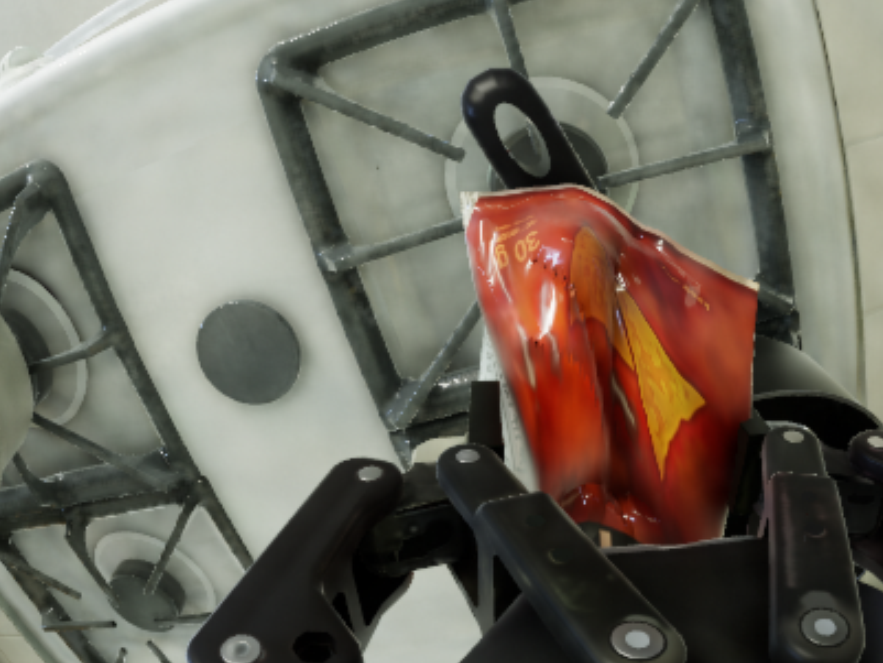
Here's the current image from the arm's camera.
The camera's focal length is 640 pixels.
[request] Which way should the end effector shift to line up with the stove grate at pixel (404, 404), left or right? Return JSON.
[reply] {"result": "left"}
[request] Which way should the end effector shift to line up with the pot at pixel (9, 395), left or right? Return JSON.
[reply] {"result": "left"}
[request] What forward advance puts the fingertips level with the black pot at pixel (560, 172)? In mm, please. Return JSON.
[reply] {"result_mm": 41}
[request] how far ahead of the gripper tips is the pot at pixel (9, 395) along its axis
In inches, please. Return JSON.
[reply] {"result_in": 5}
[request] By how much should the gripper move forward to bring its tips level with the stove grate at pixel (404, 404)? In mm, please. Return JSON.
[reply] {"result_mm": 173}
